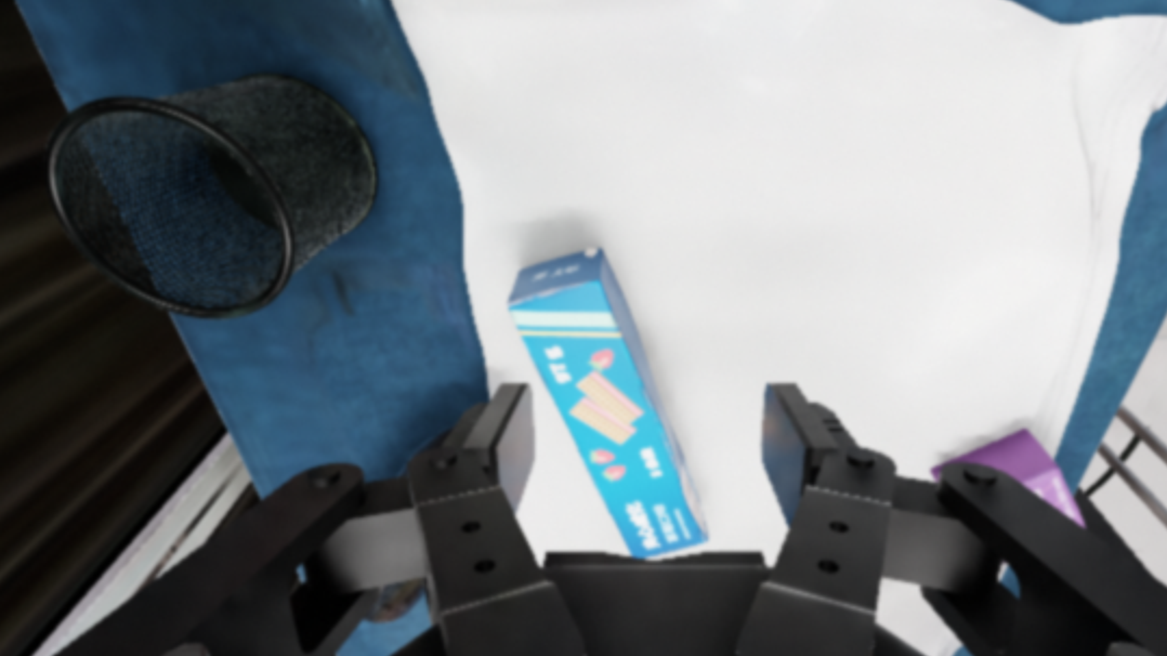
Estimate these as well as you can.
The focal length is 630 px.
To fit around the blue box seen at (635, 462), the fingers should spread 0.062m.
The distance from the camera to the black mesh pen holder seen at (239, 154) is 0.230m.
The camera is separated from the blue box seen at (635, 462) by 0.378m.
